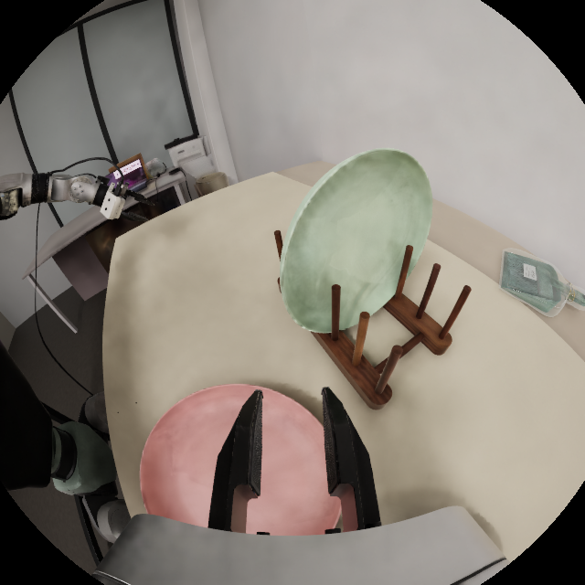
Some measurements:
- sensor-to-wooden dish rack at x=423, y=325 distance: 9.7 in
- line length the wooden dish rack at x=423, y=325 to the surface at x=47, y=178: 26.7 in
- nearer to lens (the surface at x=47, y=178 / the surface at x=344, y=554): the surface at x=344, y=554
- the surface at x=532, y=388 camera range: 6.7 in
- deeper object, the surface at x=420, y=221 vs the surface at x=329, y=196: the surface at x=420, y=221
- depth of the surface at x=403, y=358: 9.5 in
